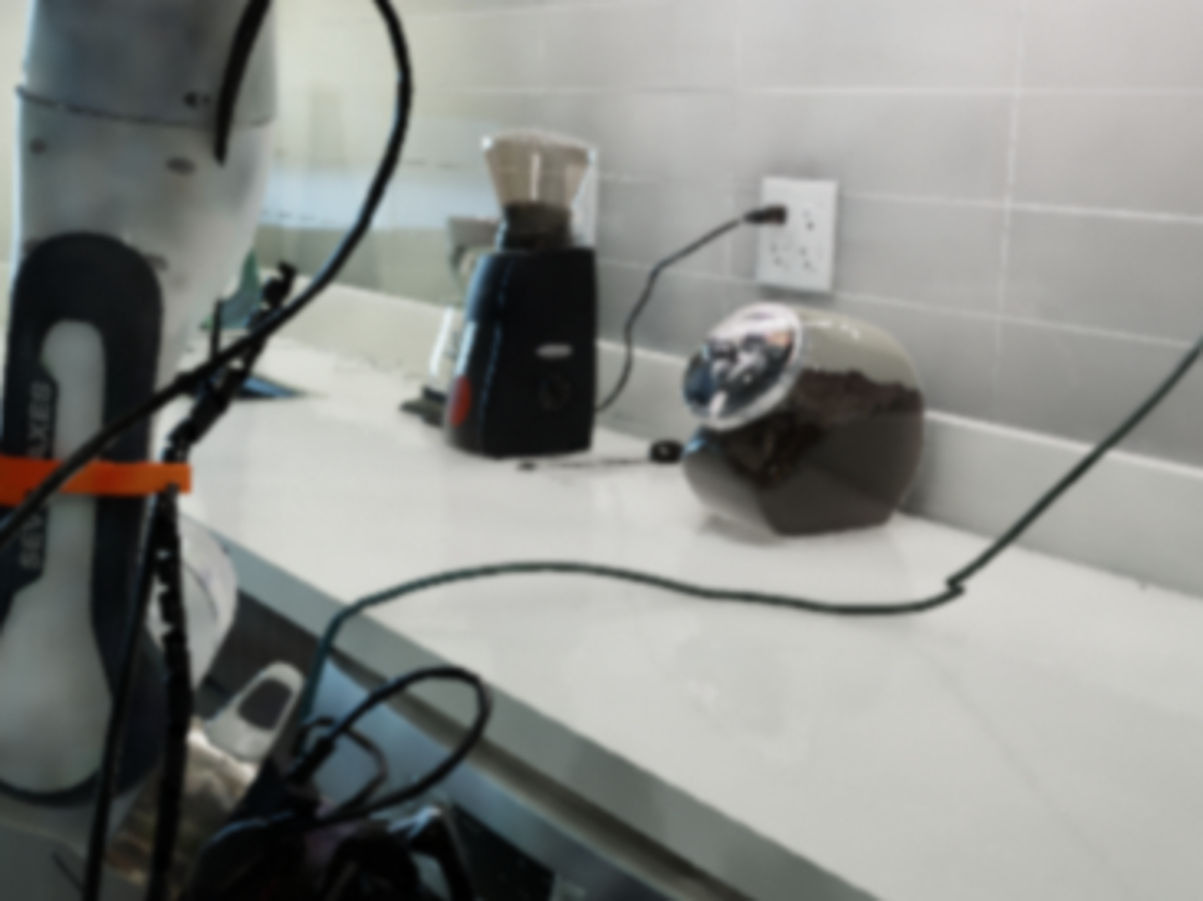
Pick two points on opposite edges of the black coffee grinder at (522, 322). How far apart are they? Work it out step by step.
Actual size: about 34.2 cm
Edges: (516, 460), (532, 141)
Size in the image = sqrt((532 - 516)^2 + (460 - 141)^2) = 319 px
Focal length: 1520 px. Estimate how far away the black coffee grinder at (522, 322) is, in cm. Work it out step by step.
Distance from the camera = focal length * actual size / size in the image = 1520 * 34.2 / 319 = 163.0 cm
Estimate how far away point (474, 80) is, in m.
2.092
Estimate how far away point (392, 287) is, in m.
2.315
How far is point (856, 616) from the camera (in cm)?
114.6
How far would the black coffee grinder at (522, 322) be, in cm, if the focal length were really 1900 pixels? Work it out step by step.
Distance from the camera = focal length * actual size / size in the image = 1900 * 34.2 / 319 = 203.7 cm
